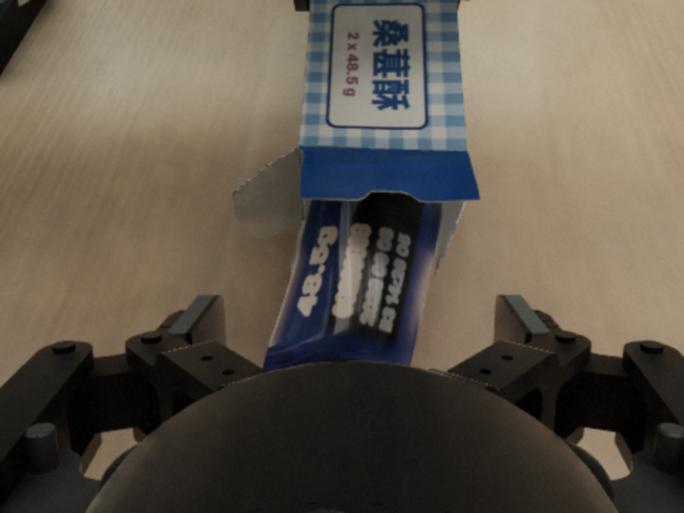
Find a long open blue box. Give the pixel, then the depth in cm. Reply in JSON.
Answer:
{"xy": [396, 66], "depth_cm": 21.9}

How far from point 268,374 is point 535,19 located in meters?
0.354

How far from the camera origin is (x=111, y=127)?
31.6 cm

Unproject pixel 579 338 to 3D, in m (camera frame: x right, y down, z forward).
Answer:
(0.057, 0.020, 0.155)

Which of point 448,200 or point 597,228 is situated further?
point 597,228

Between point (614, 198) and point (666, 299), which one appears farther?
point (614, 198)

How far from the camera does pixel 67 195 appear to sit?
0.286 metres

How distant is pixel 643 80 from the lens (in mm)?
332

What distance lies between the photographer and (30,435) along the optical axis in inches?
4.47

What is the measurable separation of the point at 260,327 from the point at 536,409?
0.414 feet

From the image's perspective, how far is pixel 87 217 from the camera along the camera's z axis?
0.277 m

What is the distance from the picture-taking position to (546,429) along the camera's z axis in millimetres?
77

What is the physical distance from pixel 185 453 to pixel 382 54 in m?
0.183

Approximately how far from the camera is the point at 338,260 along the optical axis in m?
0.195

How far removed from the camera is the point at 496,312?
19.7cm

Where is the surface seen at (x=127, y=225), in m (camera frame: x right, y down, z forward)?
(-0.089, -0.013, 0.273)

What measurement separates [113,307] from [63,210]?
0.200ft

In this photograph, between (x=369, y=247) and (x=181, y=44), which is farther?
(x=181, y=44)
